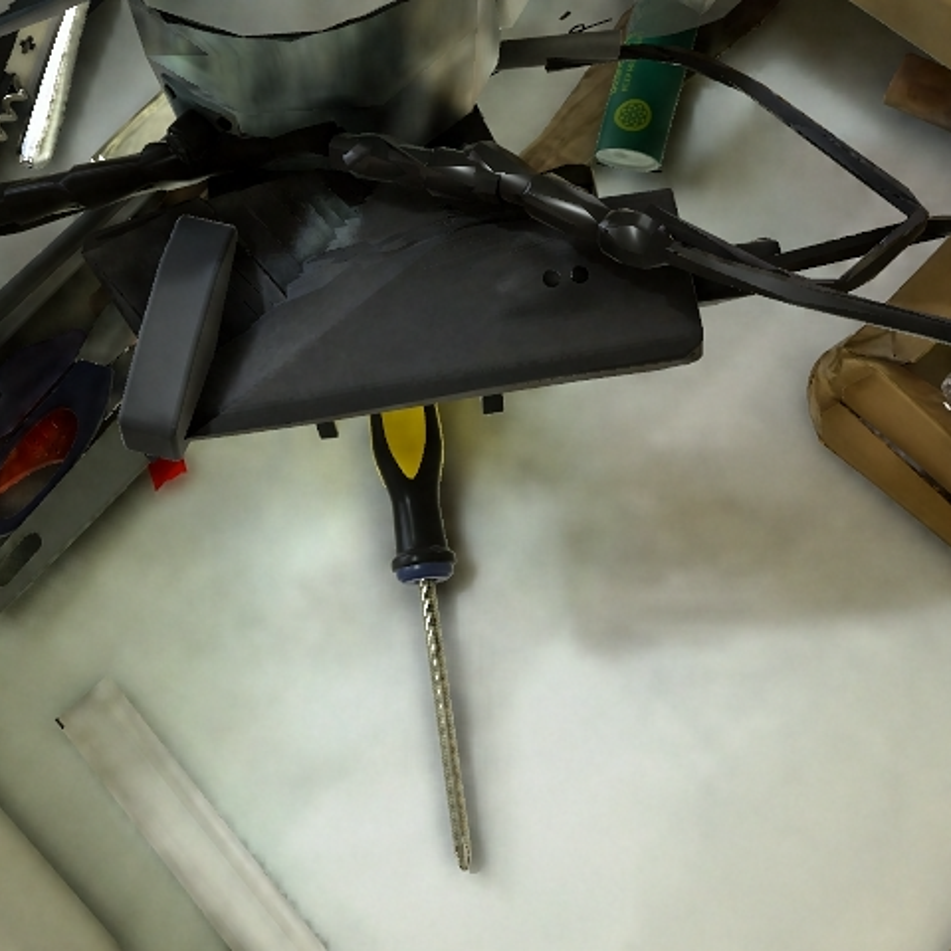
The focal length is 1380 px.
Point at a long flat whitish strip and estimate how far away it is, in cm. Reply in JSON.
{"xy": [216, 860], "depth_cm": 49.8}
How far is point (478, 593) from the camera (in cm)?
51.8
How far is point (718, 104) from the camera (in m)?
0.562
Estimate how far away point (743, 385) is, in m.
0.527
